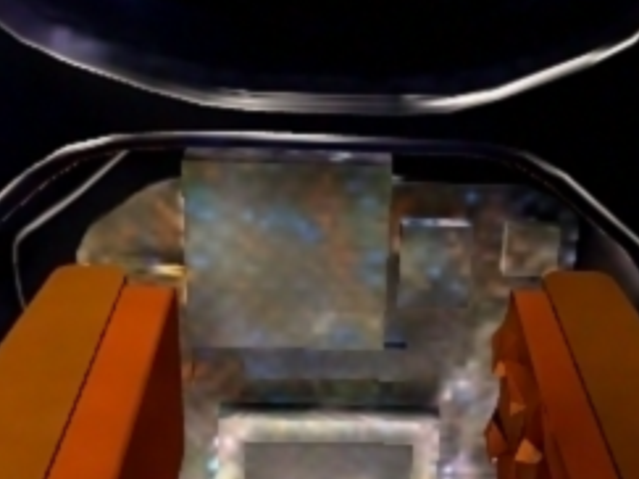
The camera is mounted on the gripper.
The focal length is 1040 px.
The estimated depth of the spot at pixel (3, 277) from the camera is 83 mm.
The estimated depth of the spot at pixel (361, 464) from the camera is 87 mm.
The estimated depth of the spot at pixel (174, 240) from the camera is 81 mm.
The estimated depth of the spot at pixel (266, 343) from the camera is 77 mm.
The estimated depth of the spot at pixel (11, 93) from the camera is 59 mm.
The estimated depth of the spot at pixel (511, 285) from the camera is 82 mm.
